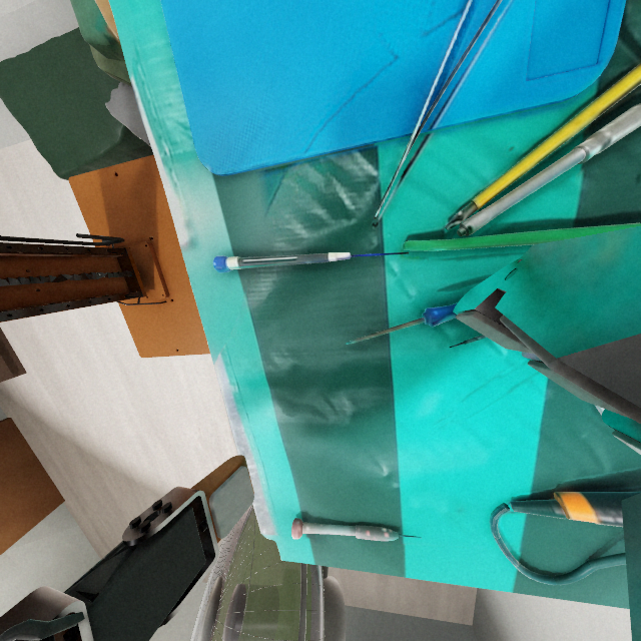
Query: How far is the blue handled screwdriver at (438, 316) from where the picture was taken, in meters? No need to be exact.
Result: 0.11 meters
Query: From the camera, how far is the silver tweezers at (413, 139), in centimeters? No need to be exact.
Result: 9 centimeters
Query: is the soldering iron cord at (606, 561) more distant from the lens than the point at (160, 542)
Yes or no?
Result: yes
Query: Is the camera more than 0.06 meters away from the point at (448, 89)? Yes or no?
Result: yes
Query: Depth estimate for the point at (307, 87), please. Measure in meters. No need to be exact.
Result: 0.10 meters
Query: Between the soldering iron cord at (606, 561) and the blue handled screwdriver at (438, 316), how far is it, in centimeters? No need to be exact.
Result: 23 centimeters
